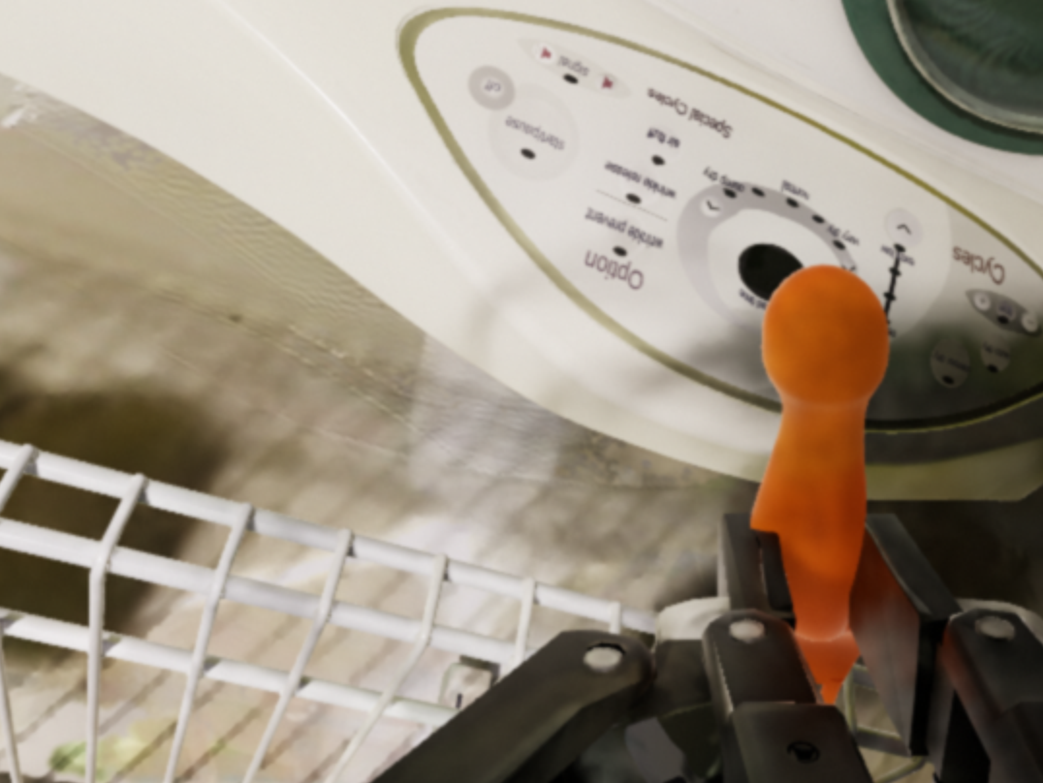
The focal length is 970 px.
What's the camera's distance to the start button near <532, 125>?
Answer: It's roughly 15.5 inches from the lens.
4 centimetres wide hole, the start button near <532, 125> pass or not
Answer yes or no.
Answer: Yes.
